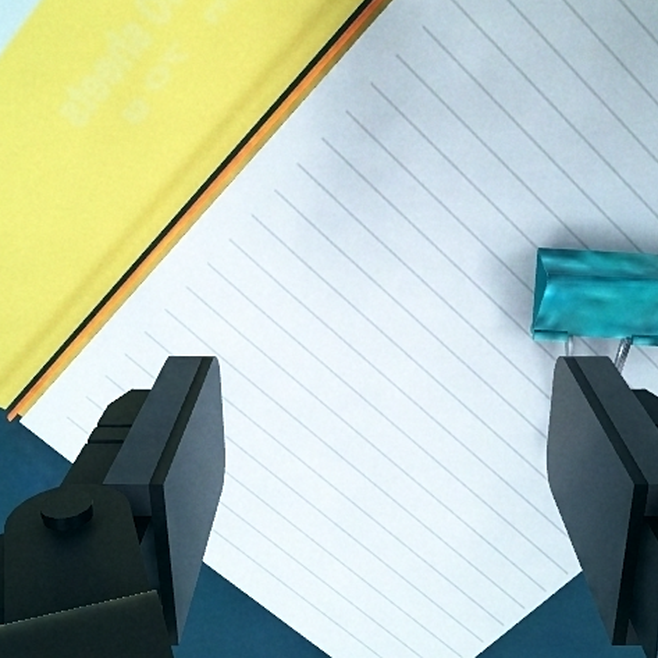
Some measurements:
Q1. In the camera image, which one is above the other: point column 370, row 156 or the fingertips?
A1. Point column 370, row 156 appears above the fingertips in the camera image.

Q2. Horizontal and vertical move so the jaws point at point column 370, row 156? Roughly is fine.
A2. 0 cm left and 2 cm up, then it's aligned.

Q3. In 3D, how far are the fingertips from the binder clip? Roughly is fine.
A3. roughly 9 cm

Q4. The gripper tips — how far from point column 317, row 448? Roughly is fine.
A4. Point column 317, row 448 is 10 cm away.

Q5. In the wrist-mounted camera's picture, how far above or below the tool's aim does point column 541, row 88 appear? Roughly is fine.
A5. Around 4 cm up, I think.

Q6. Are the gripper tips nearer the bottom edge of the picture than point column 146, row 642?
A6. No.

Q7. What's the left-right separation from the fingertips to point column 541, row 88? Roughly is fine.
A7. About 4 cm right, I think.

